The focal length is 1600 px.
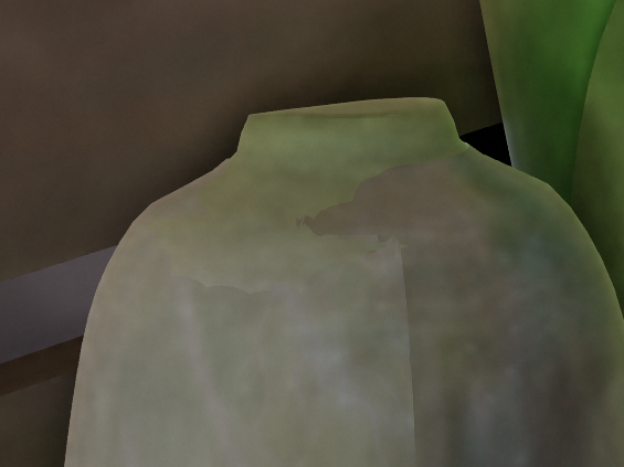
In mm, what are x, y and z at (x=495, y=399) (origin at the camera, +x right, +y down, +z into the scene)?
(16, 14, 139)

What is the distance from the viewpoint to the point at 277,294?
0.14m

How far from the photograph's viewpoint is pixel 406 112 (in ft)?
0.51

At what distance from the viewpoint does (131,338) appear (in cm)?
14.9

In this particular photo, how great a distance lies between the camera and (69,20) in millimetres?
176

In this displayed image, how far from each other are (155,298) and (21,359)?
0.05 metres

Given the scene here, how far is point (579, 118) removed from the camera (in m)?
0.18

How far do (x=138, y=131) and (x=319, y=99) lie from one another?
0.02 meters

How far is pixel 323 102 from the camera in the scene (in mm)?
194

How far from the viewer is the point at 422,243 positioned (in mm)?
142

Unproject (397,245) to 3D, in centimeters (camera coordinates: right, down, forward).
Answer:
(0.8, 0.1, 14.1)

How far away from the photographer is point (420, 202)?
0.481 ft

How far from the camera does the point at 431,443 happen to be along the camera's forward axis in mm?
137

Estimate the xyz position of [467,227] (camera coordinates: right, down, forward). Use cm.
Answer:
(1.4, 0.0, 14.5)
